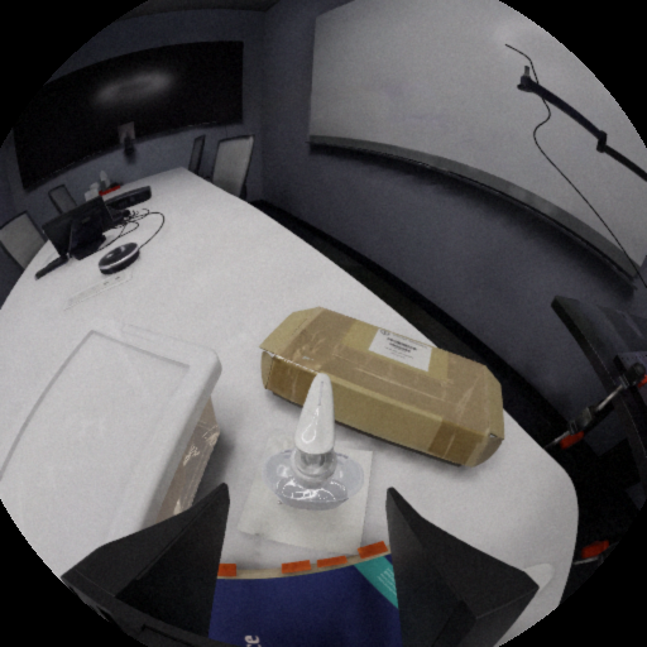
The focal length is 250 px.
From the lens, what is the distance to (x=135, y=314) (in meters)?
0.40

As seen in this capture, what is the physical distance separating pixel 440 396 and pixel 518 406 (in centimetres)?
130.2

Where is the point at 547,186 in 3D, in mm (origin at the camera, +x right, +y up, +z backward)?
(935, 571, -648)

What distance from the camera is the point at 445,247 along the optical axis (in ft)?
4.20

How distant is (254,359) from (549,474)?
1.525ft

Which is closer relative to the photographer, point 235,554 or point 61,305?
point 235,554

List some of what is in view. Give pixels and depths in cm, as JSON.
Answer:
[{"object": "black touch screen", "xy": [87, 216], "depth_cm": 54.1}, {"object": "brown cardboard box", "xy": [453, 423], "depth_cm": 21.6}, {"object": "black round conference puck", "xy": [108, 264], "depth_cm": 48.6}]

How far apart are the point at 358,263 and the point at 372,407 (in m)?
1.85

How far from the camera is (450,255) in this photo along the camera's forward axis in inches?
50.15

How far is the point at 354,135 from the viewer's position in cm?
141.7

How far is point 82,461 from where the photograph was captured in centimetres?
10.9

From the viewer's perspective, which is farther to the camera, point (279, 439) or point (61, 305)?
point (61, 305)

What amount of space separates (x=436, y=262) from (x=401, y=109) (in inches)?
37.55

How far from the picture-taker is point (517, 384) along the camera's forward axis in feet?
3.68

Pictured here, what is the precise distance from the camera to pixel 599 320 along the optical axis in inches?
10.02

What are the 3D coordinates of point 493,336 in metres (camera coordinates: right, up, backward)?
(0.952, -0.074, -1.200)

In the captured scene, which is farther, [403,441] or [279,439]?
[279,439]

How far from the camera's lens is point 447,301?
1.41m
